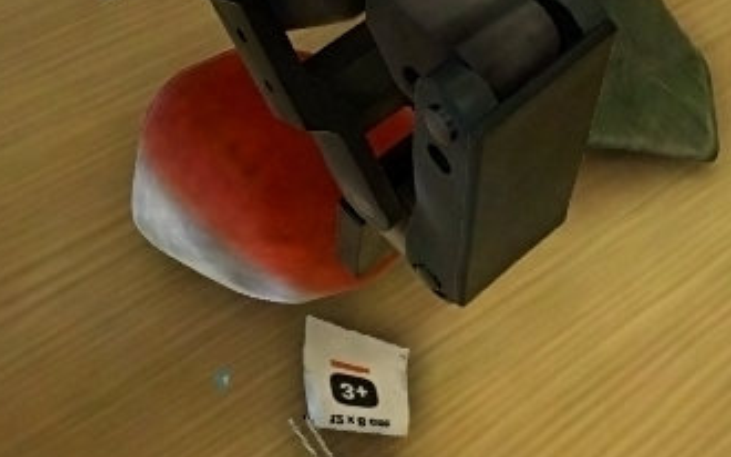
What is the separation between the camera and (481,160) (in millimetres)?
120

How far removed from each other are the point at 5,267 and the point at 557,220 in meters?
0.177

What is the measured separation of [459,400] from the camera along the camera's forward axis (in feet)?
0.910

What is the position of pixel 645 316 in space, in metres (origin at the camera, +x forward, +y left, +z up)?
(0.292, -0.087, -0.027)

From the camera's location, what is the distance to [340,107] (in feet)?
0.518

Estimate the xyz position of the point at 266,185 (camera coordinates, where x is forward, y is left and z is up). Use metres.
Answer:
(0.229, 0.022, 0.010)

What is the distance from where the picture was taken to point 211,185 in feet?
0.765

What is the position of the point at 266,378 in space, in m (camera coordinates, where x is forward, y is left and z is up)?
(0.276, 0.027, -0.042)

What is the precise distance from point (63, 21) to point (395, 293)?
0.134 metres

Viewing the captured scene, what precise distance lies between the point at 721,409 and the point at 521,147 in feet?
0.623

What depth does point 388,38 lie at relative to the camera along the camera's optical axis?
13.1cm

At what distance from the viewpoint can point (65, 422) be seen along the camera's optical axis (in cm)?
26.7

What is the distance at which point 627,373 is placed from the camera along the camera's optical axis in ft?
0.932

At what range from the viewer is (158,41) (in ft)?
1.037

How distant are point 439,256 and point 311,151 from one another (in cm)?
8.4

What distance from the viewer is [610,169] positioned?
312 millimetres

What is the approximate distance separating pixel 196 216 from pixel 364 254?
54 mm
